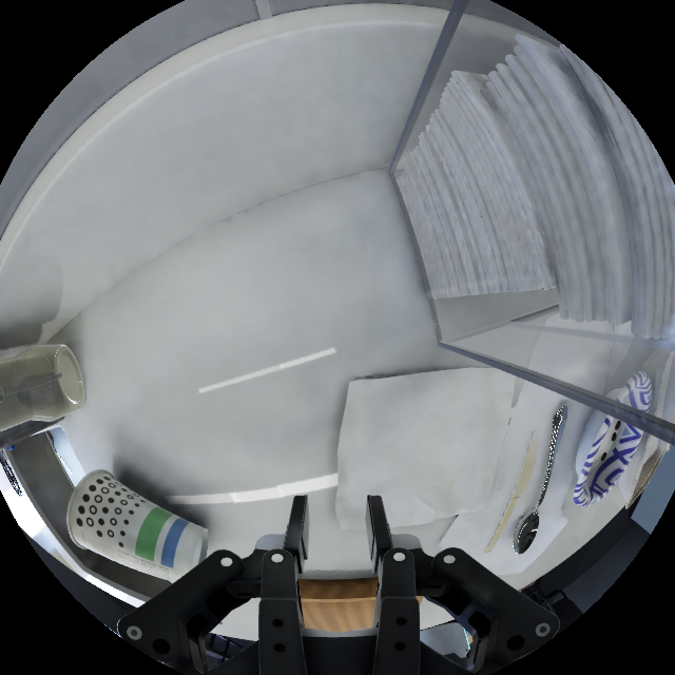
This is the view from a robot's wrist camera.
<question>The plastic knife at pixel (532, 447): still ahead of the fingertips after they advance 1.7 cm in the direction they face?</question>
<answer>yes</answer>
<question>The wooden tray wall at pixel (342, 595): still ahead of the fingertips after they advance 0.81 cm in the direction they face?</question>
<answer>yes</answer>
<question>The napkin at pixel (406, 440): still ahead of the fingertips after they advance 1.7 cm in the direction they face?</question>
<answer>yes</answer>
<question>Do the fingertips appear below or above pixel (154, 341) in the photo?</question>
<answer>below</answer>
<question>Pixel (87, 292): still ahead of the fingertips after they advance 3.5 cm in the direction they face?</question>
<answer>no</answer>
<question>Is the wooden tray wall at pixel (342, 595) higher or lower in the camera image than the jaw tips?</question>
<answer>lower</answer>
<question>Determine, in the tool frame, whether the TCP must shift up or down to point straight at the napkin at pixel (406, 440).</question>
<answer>up</answer>
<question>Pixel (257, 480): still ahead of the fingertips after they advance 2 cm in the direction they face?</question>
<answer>yes</answer>
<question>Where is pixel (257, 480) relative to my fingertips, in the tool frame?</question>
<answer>left: 5.7 cm; down: 1.6 cm; forward: 4.0 cm</answer>
